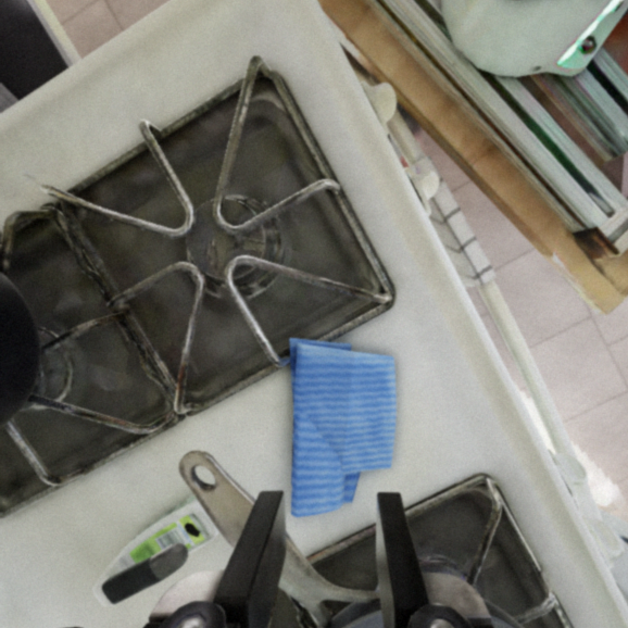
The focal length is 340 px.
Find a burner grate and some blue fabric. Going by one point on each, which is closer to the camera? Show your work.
Burner grate: at (147, 134), depth ≈ 24.8 cm
Blue fabric: at (333, 464), depth ≈ 29.5 cm
Compare the depths: 24.8 < 29.5
Closer: burner grate
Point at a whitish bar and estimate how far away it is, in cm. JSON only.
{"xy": [563, 441], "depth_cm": 44.4}
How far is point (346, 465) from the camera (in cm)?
29.8
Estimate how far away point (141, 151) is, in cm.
28.2
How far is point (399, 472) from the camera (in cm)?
31.4
